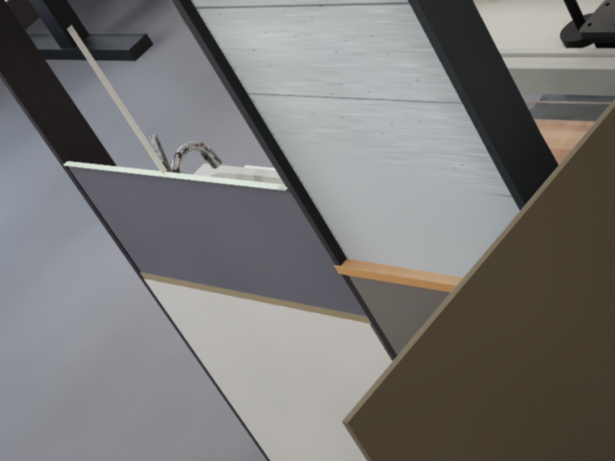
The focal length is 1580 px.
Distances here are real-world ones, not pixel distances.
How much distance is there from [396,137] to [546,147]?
14.5 cm

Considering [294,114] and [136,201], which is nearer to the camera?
[294,114]

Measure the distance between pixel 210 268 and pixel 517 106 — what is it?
2.105 feet

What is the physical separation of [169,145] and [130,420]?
0.936 meters

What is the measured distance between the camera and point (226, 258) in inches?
74.43

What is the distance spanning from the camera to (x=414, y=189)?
1.530m

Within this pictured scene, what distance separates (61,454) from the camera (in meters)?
2.689

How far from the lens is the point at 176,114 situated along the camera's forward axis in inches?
140.65

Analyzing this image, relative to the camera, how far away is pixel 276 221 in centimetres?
174.0

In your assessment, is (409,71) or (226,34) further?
(226,34)

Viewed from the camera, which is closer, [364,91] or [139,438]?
[364,91]

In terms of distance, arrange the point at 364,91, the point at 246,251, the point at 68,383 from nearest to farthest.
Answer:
1. the point at 364,91
2. the point at 246,251
3. the point at 68,383

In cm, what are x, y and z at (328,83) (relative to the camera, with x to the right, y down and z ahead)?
(2.0, -13.9, 149.8)

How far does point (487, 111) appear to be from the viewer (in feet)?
4.491

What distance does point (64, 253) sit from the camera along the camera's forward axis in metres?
3.291

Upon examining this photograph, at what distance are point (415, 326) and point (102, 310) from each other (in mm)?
1411

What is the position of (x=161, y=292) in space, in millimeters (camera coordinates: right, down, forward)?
(-193, 82, 2094)

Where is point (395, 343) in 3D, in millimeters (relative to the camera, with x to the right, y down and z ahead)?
(98, 126, 1760)

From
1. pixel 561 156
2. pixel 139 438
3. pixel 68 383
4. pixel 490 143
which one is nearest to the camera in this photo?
pixel 490 143

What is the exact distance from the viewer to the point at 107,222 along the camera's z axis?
6.726 feet

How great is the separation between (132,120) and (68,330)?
4.211 ft

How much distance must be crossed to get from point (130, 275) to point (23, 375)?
28.4 cm

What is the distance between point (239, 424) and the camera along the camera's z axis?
250.8 centimetres
